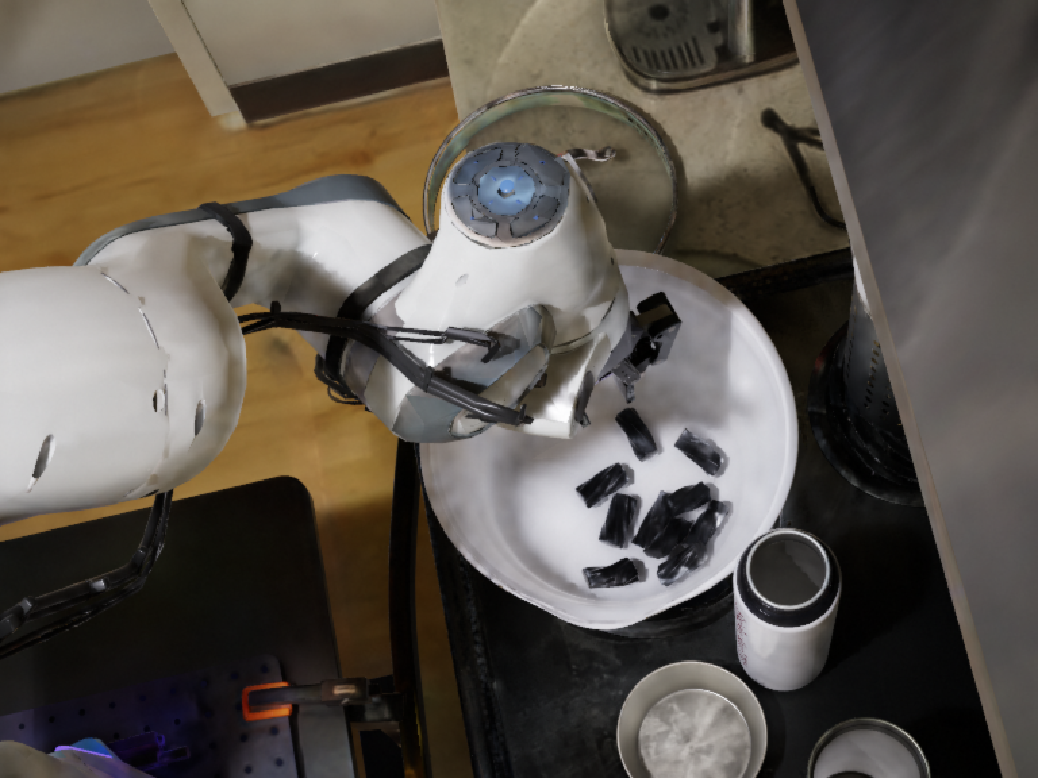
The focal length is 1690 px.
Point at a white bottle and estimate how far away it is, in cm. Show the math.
Position in the image: (804, 590)
Endpoints: (735, 609), (837, 609)
Span in pixels = 837 - 735 = 102 px
Actual span ≈ 6.9 cm
Distance from the camera = focal length · actual span / span in pixels = 1690 · 6.9 / 102 = 114.3 cm
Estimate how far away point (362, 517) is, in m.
2.354
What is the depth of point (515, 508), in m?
1.359
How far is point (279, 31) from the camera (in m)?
2.437
